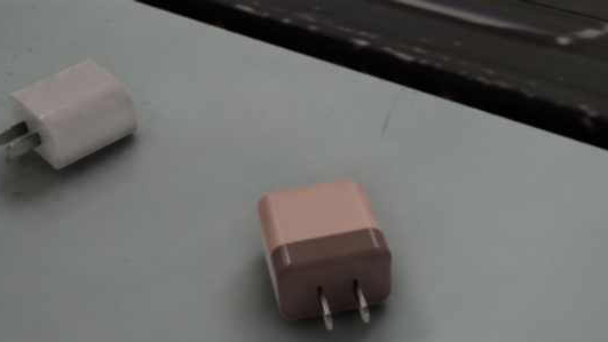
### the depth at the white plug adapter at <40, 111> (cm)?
about 37.6 cm

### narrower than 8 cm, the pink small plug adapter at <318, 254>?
yep

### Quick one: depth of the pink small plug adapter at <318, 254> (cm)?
about 29.4 cm

